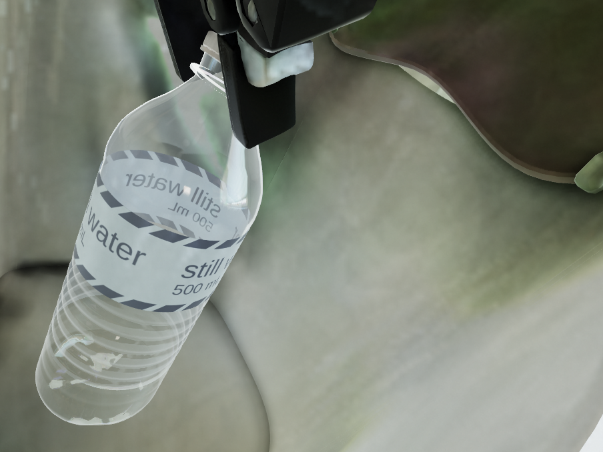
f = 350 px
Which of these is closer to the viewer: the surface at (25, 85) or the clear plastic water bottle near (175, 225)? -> clear plastic water bottle near (175, 225)
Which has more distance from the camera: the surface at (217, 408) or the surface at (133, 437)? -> surface at (217, 408)
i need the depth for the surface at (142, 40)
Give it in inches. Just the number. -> 8.3
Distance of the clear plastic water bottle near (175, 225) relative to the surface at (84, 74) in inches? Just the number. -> 5.6
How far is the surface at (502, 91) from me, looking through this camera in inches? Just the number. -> 6.3
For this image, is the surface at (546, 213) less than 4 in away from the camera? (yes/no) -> no
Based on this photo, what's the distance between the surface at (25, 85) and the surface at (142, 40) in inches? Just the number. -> 2.6
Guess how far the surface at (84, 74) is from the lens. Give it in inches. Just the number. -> 8.1
